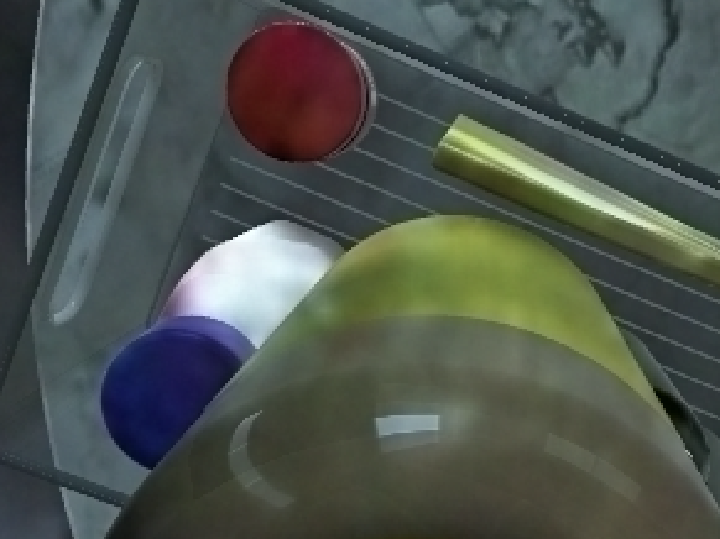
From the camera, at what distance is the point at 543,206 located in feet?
0.68

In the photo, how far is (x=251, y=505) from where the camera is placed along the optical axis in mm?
90

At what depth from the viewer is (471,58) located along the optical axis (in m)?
0.36

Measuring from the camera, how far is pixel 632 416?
10.0 cm

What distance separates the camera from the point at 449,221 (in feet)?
0.67

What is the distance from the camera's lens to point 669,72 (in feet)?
1.14

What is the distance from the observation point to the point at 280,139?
31.5cm

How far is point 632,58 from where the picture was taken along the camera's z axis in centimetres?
34.9
